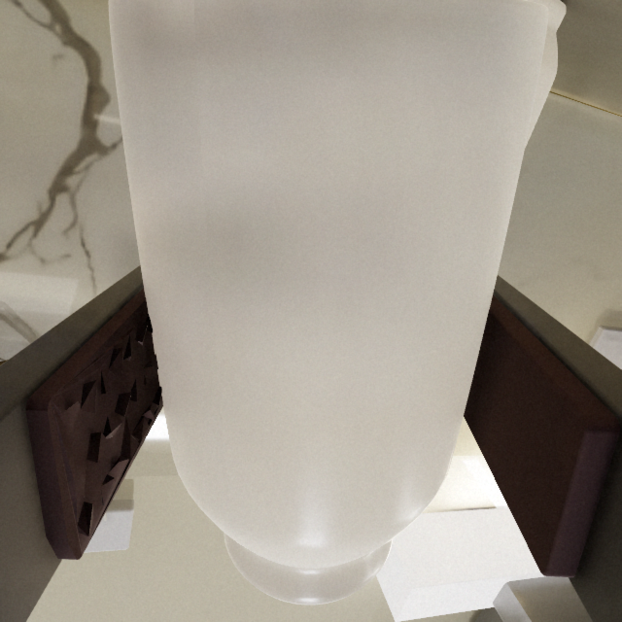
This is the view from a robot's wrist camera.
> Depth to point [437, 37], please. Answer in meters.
0.041 meters.
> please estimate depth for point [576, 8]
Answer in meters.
0.243 meters.
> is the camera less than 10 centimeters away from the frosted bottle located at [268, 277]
Yes.
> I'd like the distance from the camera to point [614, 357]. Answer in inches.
34.4 inches.
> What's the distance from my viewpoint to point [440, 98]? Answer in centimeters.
4.4 centimeters.
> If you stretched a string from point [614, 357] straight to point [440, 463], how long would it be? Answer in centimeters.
95.9 centimeters.
